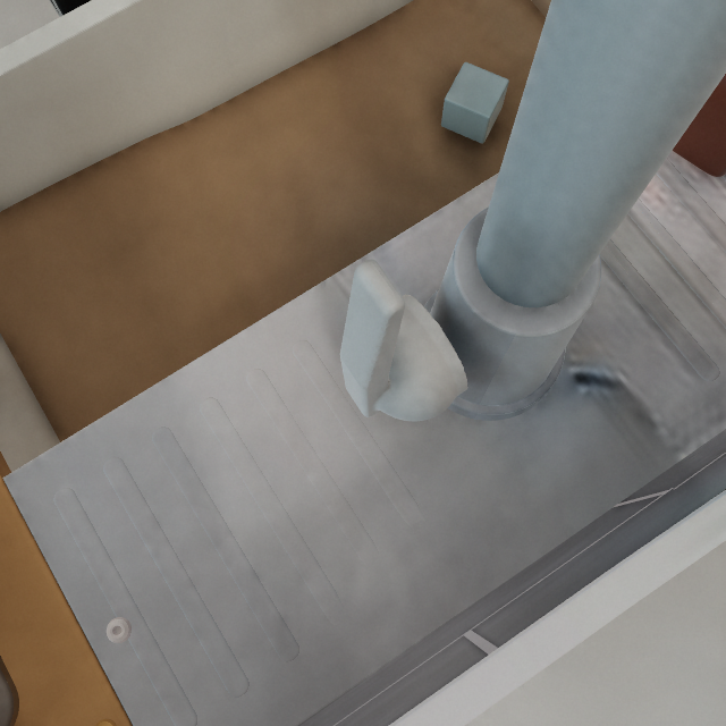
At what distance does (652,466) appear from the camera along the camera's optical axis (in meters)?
0.248

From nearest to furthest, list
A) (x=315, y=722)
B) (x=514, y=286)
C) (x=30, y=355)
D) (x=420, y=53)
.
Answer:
(x=514, y=286), (x=315, y=722), (x=30, y=355), (x=420, y=53)

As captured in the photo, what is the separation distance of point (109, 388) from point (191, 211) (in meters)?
0.095

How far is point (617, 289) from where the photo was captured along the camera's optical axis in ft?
0.870

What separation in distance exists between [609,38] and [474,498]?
0.173 metres

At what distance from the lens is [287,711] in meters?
0.233

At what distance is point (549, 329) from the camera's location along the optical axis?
0.186 m

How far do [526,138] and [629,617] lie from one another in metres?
0.708

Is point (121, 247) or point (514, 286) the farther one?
point (121, 247)

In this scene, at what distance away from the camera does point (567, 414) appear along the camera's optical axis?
254mm

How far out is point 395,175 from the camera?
0.392 meters

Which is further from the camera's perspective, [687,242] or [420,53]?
[420,53]

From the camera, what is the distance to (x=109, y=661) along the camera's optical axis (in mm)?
238

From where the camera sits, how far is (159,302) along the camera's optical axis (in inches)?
14.31

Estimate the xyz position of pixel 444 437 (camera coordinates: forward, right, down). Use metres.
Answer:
(0.254, 0.027, 0.024)

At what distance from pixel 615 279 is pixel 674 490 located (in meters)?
0.094

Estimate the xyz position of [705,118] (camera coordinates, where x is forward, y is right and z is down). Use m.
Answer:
(0.252, 0.111, -0.080)
